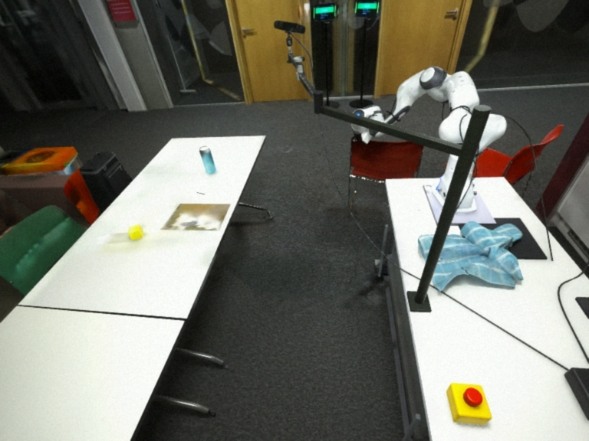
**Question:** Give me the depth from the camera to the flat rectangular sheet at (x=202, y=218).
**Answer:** 1.56 metres.

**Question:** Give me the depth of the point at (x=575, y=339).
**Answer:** 0.93 metres.

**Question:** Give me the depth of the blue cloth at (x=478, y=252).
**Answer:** 1.15 metres.

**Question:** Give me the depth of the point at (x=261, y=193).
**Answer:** 2.96 metres.

